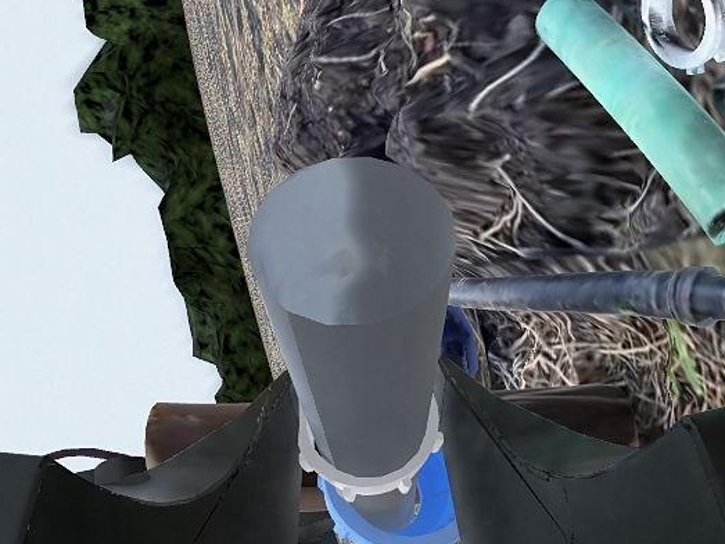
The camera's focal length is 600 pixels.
The segment joining the grey pipe at pixel (390,264) and the thin dark pipe at pixel (715,296) has a length of 129 mm.
The grey pipe at pixel (390,264) is roughly 25 mm across.
